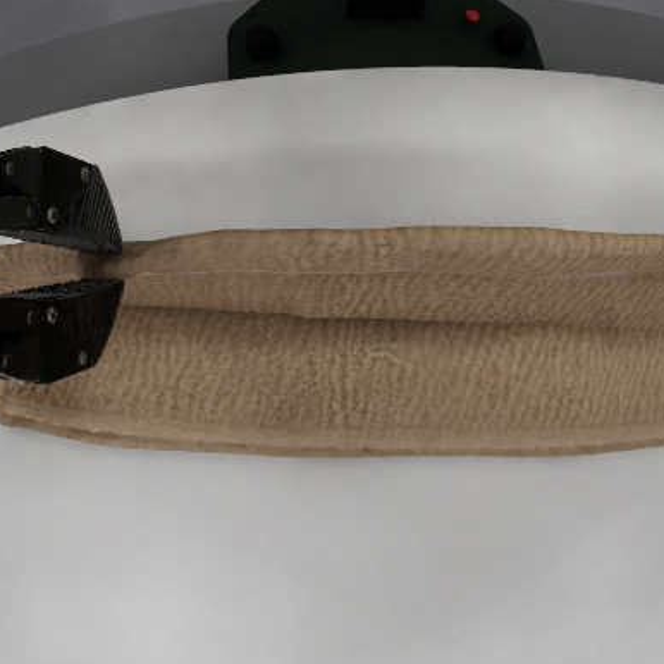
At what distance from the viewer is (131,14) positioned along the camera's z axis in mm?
1073

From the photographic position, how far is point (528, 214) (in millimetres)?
283

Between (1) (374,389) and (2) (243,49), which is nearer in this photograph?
(1) (374,389)

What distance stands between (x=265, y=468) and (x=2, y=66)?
153.1cm

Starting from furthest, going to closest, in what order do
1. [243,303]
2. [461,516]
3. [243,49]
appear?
[243,49]
[461,516]
[243,303]

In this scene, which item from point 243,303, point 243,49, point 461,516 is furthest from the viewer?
point 243,49

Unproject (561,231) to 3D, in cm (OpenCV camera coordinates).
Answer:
(10.4, -4.3, 19.6)

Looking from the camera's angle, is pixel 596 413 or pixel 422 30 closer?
pixel 596 413

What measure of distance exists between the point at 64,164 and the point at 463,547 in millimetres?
292

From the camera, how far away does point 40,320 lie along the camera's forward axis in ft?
0.384

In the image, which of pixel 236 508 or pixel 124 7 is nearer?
pixel 236 508

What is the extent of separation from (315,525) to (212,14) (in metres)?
1.302

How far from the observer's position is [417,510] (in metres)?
0.276

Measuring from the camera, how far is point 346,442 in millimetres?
267

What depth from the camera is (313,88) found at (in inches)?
11.16

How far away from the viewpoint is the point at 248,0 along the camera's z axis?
1.080 meters

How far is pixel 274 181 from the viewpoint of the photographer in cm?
28.1

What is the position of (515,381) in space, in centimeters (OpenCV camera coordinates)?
(10.9, 3.0, 27.0)

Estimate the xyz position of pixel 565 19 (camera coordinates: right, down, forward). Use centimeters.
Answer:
(73.1, -89.0, 110.1)

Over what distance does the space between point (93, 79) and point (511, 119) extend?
122.3 cm

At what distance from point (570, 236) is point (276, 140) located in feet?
0.603

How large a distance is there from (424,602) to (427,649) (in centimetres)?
4.0

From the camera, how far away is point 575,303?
0.835 ft
